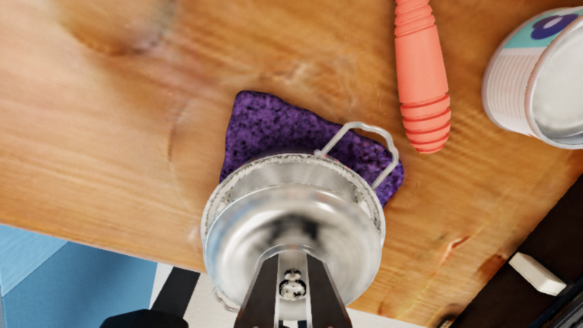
In the image seen by the wrist camera, must the arm shift upward or downward to aim at the fork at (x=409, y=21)? Use a full sentence.
Answer: Going by the hand-eye camera, the hand must shift toward the fork up.
Operator check: the fork left or right of TCP? Tell me briefly.
Answer: Measured against the claw, the fork lies right.
i need the depth for the fork
(in centimetres) Use a full sentence.
Answer: The fork has a depth from the camera of 11.9 cm.
